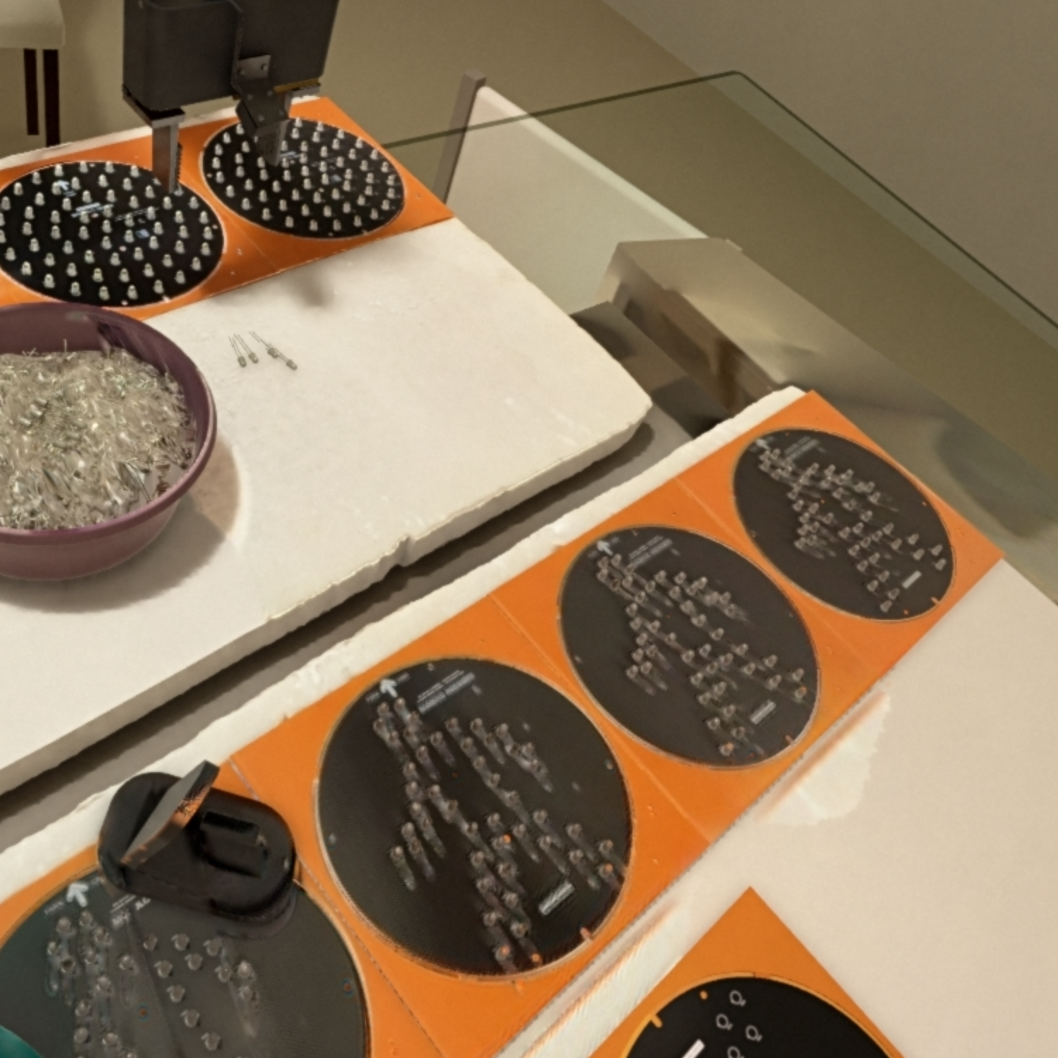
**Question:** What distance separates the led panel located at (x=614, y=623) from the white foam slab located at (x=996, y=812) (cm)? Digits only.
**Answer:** 28.0

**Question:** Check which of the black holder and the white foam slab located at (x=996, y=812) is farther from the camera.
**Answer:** white foam slab

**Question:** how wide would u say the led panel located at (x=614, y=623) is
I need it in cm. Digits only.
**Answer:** 20.6

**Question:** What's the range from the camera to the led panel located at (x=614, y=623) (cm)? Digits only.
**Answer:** 76.0

